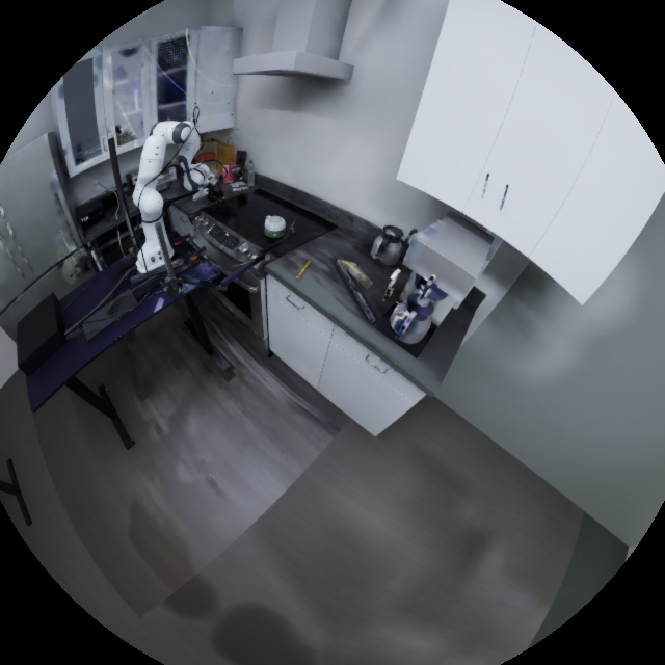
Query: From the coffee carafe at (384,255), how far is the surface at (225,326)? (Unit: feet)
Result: 4.7 feet
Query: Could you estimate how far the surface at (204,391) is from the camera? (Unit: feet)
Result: 5.5 feet
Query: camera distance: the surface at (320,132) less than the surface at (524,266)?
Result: No
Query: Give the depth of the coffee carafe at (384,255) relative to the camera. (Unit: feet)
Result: 4.2 feet
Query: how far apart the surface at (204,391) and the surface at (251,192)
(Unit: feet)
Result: 4.9 feet
